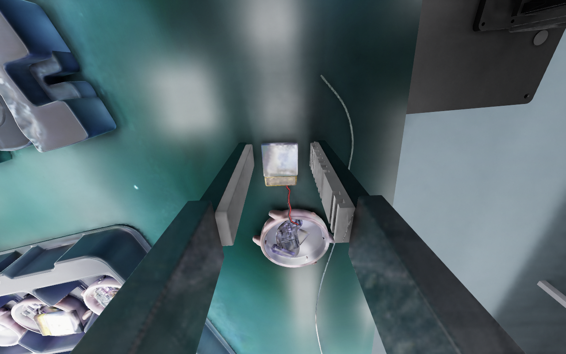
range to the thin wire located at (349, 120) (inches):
3.8
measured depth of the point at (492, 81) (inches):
18.9
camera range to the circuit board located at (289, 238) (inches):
4.9
